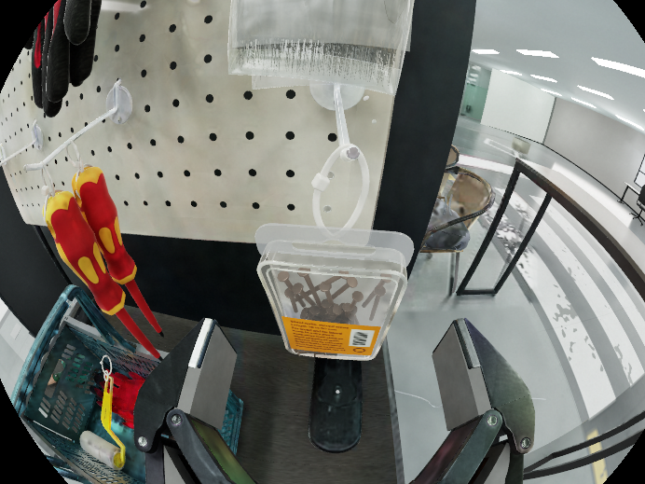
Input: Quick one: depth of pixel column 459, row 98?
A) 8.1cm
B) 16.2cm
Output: B
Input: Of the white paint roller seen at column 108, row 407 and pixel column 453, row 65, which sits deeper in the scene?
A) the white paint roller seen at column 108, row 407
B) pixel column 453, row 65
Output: A
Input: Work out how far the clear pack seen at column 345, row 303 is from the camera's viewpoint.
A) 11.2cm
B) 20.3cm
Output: A
